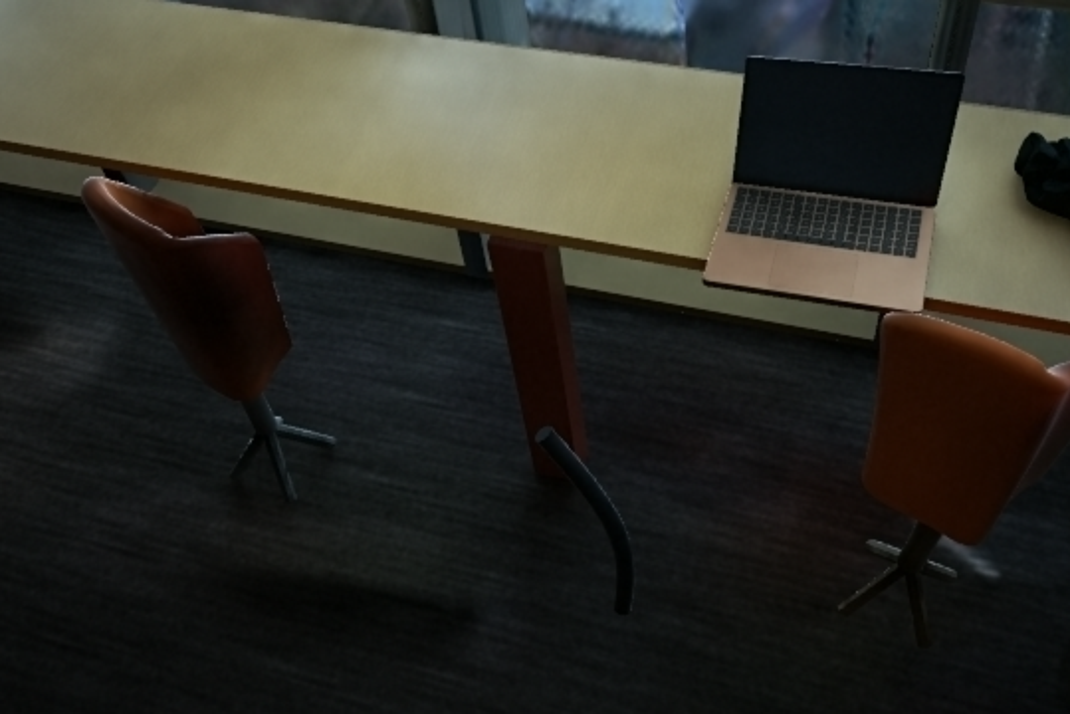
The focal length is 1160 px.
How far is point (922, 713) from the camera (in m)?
2.101
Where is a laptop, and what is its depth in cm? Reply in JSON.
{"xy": [791, 201], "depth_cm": 186.1}
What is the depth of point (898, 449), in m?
1.816
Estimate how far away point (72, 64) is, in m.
2.293
